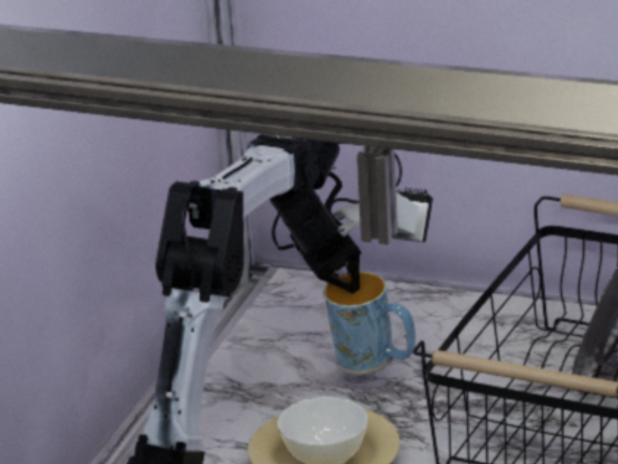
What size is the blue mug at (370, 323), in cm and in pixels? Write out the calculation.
Actual size ~ 13.6 cm
Endpoints: (362, 272), (378, 371)
Size in pixels = sqrt((378 - 362)**2 + (371 - 272)**2) = 100 px
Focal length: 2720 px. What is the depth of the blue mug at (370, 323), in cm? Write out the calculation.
Depth = focal length * actual size / size in pixels = 2720 * 13.6 / 100 = 369.9 cm
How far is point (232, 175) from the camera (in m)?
3.39
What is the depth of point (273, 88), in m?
2.76
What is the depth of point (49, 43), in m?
2.84
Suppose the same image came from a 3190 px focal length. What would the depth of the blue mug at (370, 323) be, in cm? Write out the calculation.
Depth = focal length * actual size / size in pixels = 3190 * 13.6 / 100 = 433.8 cm
